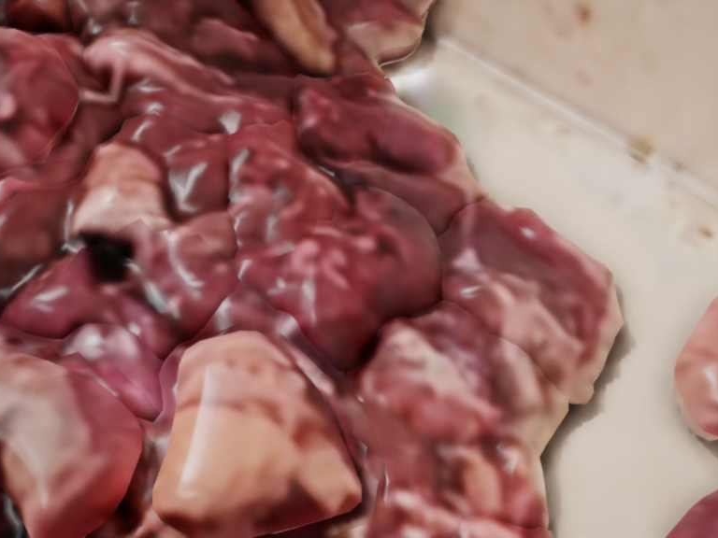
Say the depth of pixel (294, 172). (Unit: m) 0.188
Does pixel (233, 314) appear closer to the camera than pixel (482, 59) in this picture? Yes.
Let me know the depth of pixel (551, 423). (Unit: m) 0.197
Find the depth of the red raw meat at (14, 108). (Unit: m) 0.174
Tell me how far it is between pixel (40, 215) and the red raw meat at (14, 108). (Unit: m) 0.019
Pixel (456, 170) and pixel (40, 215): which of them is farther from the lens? pixel (456, 170)
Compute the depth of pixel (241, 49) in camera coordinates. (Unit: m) 0.217
